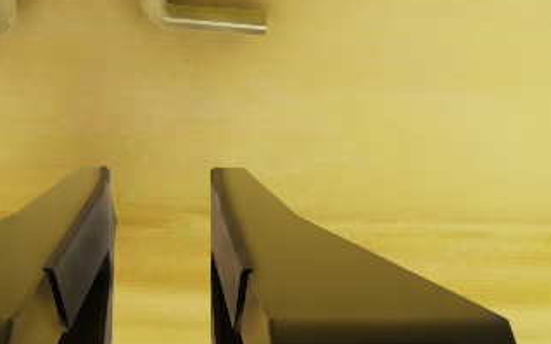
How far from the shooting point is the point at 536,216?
30.1 centimetres

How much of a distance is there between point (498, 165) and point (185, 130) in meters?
0.076

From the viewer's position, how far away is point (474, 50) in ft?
0.863

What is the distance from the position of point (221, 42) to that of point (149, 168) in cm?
4.3

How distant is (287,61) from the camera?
10.35 inches

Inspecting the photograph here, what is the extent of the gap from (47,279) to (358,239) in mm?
196

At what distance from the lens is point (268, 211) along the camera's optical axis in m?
0.141

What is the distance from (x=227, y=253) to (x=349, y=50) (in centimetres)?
13.6

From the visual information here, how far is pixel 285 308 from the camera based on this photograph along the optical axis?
0.102m

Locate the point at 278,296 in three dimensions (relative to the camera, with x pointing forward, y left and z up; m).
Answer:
(0.106, 0.000, -0.011)

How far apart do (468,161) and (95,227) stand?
0.159 m

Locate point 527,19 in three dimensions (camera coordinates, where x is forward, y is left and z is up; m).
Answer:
(0.257, -0.054, 0.033)

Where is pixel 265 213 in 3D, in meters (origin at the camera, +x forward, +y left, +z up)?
(0.140, 0.001, -0.005)

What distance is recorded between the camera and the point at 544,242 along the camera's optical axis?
308 mm

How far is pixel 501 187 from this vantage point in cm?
29.3

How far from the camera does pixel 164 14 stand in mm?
246

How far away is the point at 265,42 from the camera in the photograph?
0.850ft
